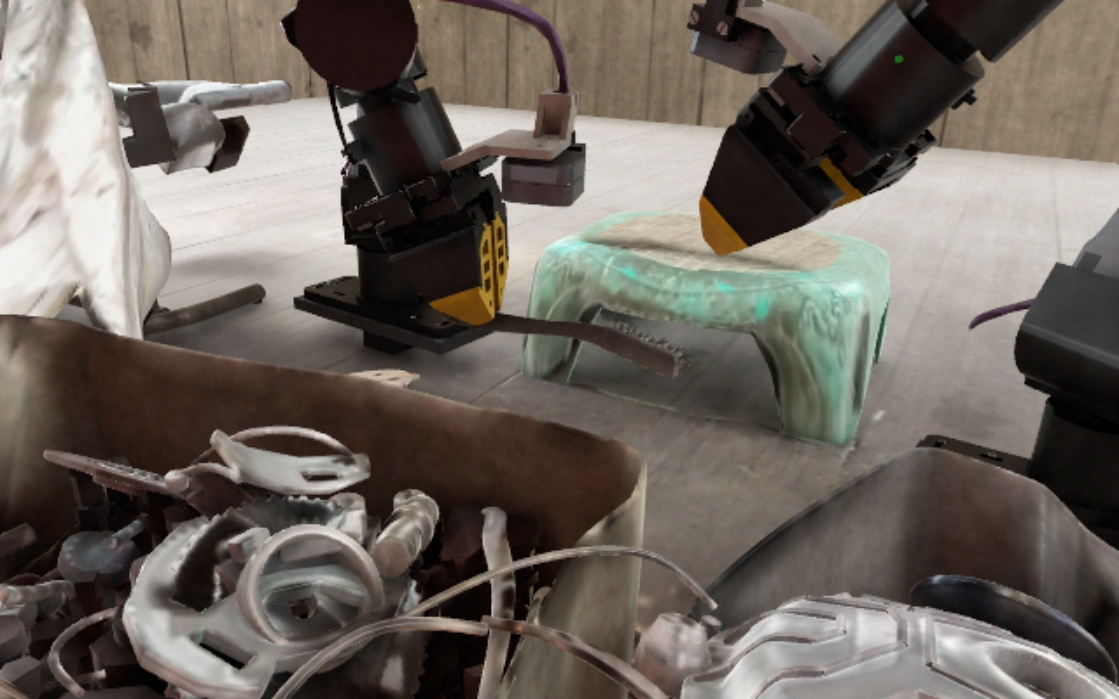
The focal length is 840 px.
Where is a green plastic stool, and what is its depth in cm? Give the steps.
Location: (771, 292)
Endpoints: (549, 246), (880, 354)
Span in pixels = √((880 - 549)² + (354 - 246)²) = 348 px
Physical span ≈ 31.0 cm
Distance = focal length · physical span / span in pixels = 840 · 31.0 / 348 = 74.8 cm
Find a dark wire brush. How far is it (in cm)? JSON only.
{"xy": [630, 346], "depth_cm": 52.1}
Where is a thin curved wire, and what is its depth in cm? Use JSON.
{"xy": [642, 689], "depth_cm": 22.4}
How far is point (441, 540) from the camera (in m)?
0.382
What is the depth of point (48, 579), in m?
0.431
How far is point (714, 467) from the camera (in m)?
0.666
